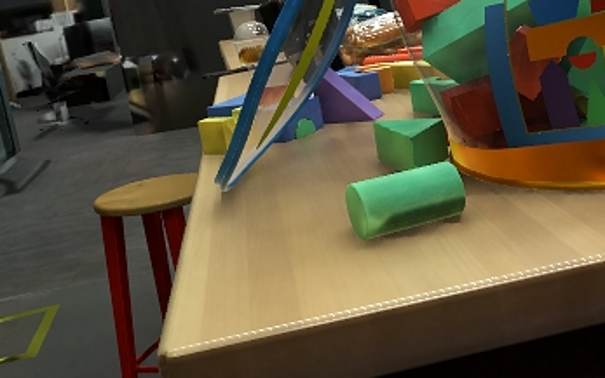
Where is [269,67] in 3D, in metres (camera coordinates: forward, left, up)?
(0.546, 0.023, 0.085)

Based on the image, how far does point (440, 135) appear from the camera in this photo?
67.3 centimetres

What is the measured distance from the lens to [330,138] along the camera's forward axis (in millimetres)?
866

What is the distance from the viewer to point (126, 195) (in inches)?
87.25

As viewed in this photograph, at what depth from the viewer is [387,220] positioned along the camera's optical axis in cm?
50.1

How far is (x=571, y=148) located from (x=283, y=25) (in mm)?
219

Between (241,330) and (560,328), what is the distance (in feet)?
0.563

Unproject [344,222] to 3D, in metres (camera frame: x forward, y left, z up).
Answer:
(0.559, -0.030, -0.024)

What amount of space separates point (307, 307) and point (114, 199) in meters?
1.846

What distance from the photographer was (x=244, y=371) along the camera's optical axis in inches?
16.09

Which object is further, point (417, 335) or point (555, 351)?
point (555, 351)

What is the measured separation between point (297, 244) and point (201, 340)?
13.4 cm

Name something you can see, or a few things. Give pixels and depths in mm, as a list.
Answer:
- green cylinder block (408, 206): 503 mm
- stool (133, 199): 2163 mm

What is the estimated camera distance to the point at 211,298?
0.464 m

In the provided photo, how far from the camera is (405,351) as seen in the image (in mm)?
414

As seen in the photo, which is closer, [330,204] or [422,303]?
[422,303]

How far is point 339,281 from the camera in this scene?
452 mm

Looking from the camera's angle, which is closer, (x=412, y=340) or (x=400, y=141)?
(x=412, y=340)
